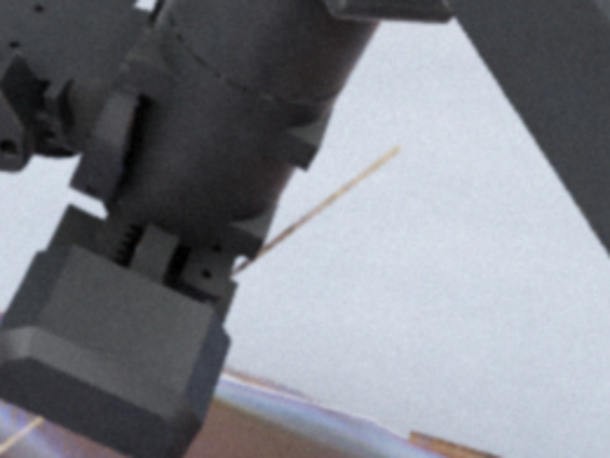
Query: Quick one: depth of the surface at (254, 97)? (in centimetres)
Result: Looks like 41.0 centimetres.
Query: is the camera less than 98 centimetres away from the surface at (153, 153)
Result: Yes.
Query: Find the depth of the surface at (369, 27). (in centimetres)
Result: It's 40.4 centimetres away.
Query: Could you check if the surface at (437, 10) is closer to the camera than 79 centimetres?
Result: Yes.
